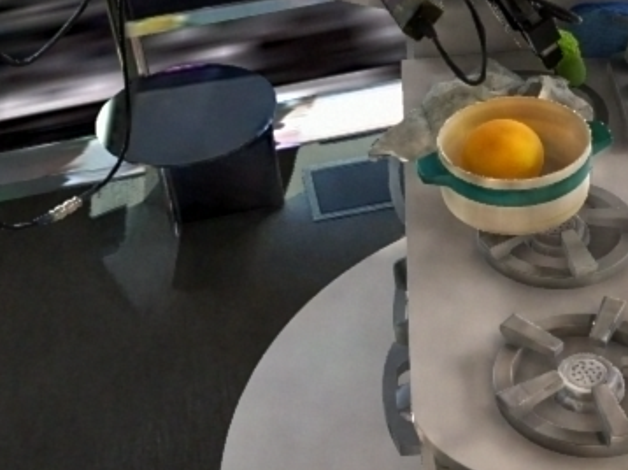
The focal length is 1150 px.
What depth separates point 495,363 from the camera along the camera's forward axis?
2.761ft

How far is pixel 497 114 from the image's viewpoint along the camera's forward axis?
987mm

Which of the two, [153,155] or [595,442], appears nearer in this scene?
[595,442]

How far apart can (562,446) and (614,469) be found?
0.036 m

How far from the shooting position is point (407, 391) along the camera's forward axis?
906 mm

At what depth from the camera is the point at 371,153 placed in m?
1.089

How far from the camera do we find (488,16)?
1.179 metres

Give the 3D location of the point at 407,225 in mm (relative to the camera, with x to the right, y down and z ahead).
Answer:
(81, -8, 996)

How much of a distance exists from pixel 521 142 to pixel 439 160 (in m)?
0.067

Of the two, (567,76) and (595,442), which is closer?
(595,442)

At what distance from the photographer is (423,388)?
2.776 ft

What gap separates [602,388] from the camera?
0.793 m

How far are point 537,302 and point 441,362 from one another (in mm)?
98

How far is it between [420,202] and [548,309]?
0.174 m

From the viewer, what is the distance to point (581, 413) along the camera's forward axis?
0.811m

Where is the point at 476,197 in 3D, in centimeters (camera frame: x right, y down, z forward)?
(12.7, -3.0, 90.7)

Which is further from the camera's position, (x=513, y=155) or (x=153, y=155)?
(x=153, y=155)
